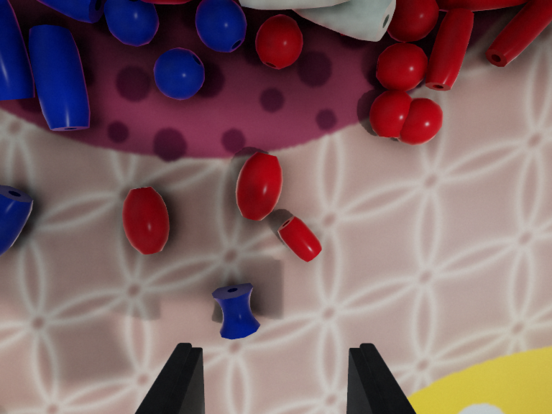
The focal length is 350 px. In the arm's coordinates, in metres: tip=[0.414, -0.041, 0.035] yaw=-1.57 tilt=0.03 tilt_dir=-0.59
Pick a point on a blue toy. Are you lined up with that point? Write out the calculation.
Blue toy: pixel (238, 324)
Spot straight below the gripper: (274, 315)
Error right in the image ≈ -0.013 m
Error up in the image ≈ 0.003 m
Image right, in the arm's axes = (cos(yaw), sin(yaw)) = (cos(-1.57), sin(-1.57)) = (0.001, -1.000)
Image up, in the arm's axes = (-sin(yaw), cos(yaw)) = (1.000, 0.001)
Move = error right * image right + error up * image up = -0.013 * (0.001, -1.000) + 0.003 * (1.000, 0.001) = (0.003, 0.013) m
Goal = tip + move = (0.414, -0.041) + (0.003, 0.013) = (0.417, -0.028) m
Distance to move = sqrt(0.003^2 + 0.013^2) = 0.013 m
Lined up (within 0.02 m)? 0.013 < 0.02, so yes
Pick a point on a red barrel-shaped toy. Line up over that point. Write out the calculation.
Red barrel-shaped toy: pixel (256, 193)
Spot straight below the gripper: (274, 315)
Error right in the image ≈ -0.006 m
Error up in the image ≈ 0.051 m
Image right, in the arm's axes = (cos(yaw), sin(yaw)) = (cos(-1.57), sin(-1.57)) = (0.001, -1.000)
Image up, in the arm's axes = (-sin(yaw), cos(yaw)) = (1.000, 0.001)
Move = error right * image right + error up * image up = -0.006 * (0.001, -1.000) + 0.051 * (1.000, 0.001) = (0.051, 0.006) m
Goal = tip + move = (0.414, -0.041) + (0.051, 0.006) = (0.465, -0.035) m
Distance to move = sqrt(0.051^2 + 0.006^2) = 0.051 m
Lined up before the move (within 0.02 m)? 0.051 >= 0.02, so no
